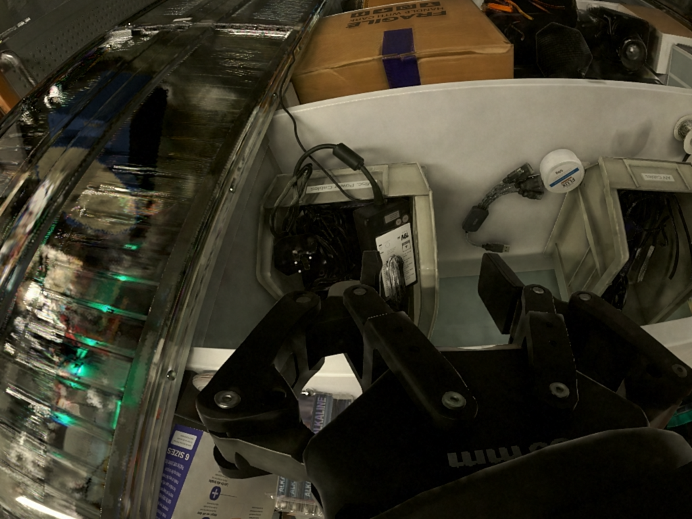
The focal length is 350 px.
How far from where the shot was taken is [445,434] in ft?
0.21

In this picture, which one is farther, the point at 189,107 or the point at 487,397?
the point at 189,107

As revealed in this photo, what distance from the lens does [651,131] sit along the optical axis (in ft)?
1.11

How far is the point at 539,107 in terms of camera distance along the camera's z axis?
14.09 inches

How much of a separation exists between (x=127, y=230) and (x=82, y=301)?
0.231 ft

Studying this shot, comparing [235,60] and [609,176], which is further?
[235,60]

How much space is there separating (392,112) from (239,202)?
0.21m

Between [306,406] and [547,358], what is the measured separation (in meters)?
0.20

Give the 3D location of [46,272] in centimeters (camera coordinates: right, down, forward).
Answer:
(-24.7, 1.1, 21.6)

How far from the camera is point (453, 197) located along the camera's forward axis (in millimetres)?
505

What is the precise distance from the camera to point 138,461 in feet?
0.53

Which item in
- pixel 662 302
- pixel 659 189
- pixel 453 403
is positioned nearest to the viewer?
pixel 453 403

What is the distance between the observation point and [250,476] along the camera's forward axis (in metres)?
0.07

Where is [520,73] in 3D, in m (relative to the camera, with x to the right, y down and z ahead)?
(0.322, -0.344, 0.532)

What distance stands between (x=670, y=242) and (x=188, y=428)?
66.4 centimetres

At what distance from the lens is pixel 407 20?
0.52m

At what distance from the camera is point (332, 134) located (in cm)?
43.2

